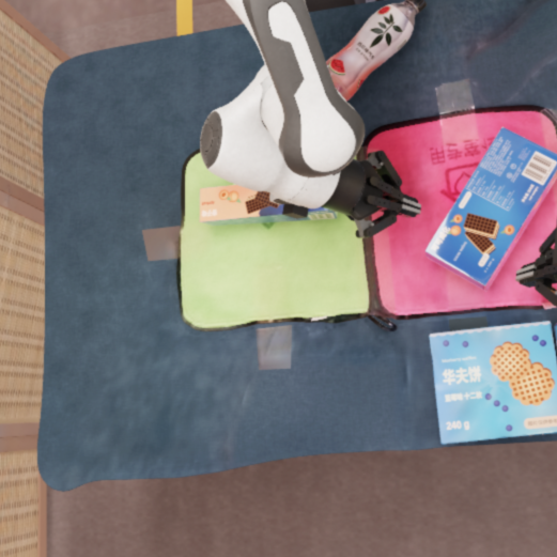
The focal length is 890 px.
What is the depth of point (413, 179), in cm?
135.9
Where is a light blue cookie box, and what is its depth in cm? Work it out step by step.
Location: (515, 371)
Edge pixels: (491, 327), (503, 438)
Size in pixels = √((503 − 491)² + (438 − 327)²) = 112 px
True size ≈ 14.8 cm
Distance = focal length × true size / size in pixels = 890 × 14.8 / 112 = 117.6 cm
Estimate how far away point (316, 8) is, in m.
1.680
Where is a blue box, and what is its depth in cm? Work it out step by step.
Location: (496, 207)
Edge pixels: (454, 273), (534, 143)
Size in pixels = √((534 − 454)² + (273 − 143)²) = 153 px
True size ≈ 21.8 cm
Distance = focal length × true size / size in pixels = 890 × 21.8 / 153 = 126.8 cm
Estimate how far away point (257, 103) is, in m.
1.074
